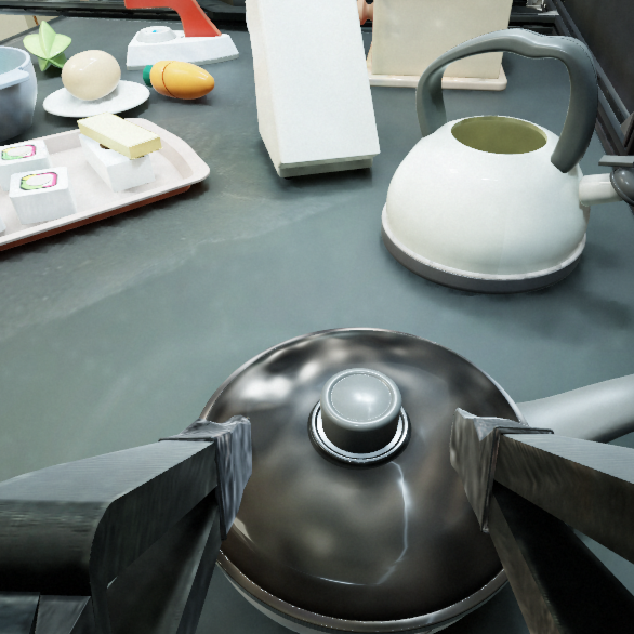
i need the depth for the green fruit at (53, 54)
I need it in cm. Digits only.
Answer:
60.4
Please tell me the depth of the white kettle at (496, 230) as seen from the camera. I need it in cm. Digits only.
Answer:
28.5
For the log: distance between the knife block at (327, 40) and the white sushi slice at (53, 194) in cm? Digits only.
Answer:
21.7
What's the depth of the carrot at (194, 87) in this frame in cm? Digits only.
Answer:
53.2
